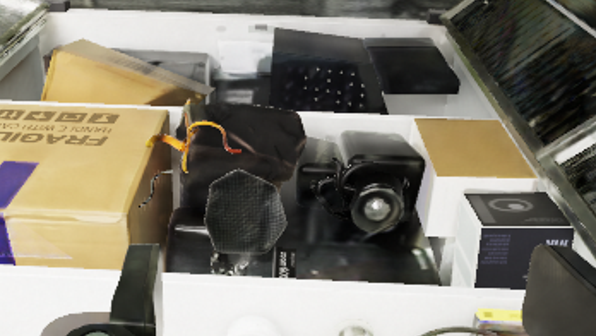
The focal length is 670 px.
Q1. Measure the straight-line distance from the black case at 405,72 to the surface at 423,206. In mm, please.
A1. Roughly 512 mm

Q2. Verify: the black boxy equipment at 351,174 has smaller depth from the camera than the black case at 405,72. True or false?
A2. True

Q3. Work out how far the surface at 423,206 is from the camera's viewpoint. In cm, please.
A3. Roughly 94 cm

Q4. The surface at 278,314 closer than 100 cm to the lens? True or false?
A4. True

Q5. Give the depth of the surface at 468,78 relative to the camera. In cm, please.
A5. Roughly 133 cm

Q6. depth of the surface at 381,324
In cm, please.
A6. Roughly 68 cm

